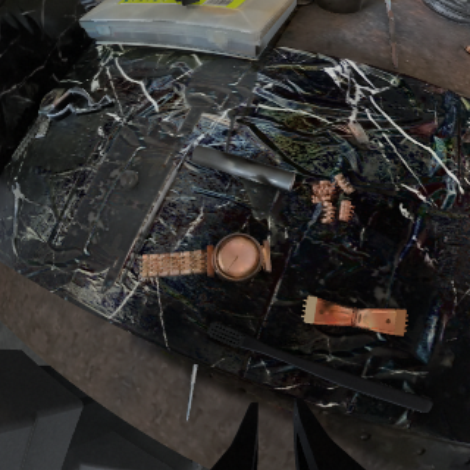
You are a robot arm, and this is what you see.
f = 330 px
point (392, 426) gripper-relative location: right by 100 millimeters, down by 101 millimeters, forward by 59 millimeters
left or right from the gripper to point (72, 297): left
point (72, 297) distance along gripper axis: 142 millimeters
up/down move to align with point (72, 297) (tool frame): down by 29 millimeters
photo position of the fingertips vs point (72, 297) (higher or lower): lower
